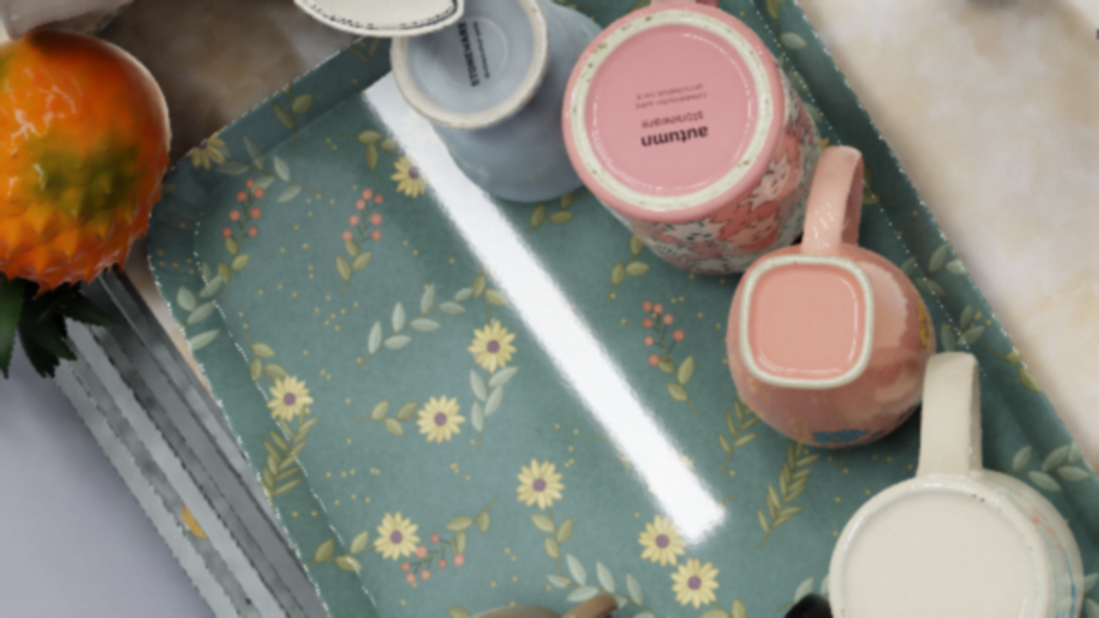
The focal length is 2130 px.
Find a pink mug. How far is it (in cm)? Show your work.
Pixel: (828, 328)
Edge pixels: (726, 347), (902, 271)
Apparent span = √((902 - 726)² + (347 - 271)²) = 192 px
Real span ≈ 7.6 cm
Depth = focal length · real span / apparent span = 2130 · 7.6 / 192 = 84.3 cm
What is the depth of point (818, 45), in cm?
89.7
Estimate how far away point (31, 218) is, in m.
0.906
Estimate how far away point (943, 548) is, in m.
0.736
